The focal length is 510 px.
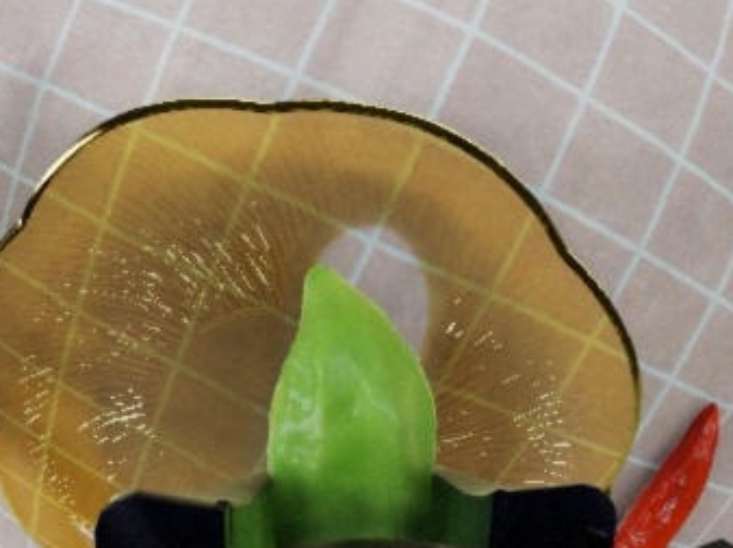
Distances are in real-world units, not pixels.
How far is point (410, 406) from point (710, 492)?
0.677 ft

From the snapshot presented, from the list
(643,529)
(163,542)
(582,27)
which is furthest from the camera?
(643,529)

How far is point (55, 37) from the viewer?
0.506 feet

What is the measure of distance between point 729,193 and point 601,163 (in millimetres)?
65

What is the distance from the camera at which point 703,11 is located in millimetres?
150

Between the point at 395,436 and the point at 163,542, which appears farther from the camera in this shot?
the point at 395,436

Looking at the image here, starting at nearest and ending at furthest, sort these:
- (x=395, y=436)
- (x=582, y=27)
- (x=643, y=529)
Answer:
(x=395, y=436)
(x=582, y=27)
(x=643, y=529)

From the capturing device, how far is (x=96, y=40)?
15.5 cm

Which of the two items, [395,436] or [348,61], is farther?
[348,61]

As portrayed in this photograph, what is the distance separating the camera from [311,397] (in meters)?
0.115

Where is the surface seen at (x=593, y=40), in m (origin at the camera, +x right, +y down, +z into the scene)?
(0.083, -0.081, 0.155)

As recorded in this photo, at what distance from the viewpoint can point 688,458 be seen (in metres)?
0.181

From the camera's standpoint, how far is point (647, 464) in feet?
0.649

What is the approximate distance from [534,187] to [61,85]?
0.593 ft

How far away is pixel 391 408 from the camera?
0.367ft

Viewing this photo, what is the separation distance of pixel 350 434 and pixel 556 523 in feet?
0.166

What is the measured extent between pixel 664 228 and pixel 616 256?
0.93 inches

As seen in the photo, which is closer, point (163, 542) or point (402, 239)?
point (163, 542)

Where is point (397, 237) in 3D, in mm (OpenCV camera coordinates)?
(10, -12, 167)

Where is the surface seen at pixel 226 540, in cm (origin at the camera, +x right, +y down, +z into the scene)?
(-2.2, 4.5, 7.4)

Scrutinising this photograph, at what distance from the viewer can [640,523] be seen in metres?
0.186

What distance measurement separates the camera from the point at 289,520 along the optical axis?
11.9 centimetres

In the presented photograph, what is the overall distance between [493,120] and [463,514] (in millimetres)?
121
